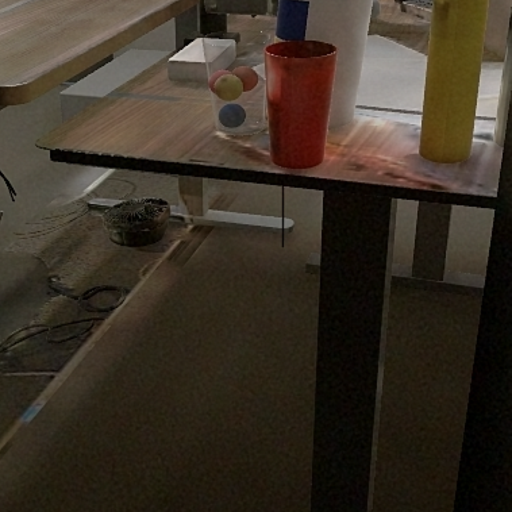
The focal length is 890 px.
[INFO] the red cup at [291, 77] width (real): 67 mm
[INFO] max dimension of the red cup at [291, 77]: 144 mm
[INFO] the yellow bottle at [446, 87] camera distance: 944 mm
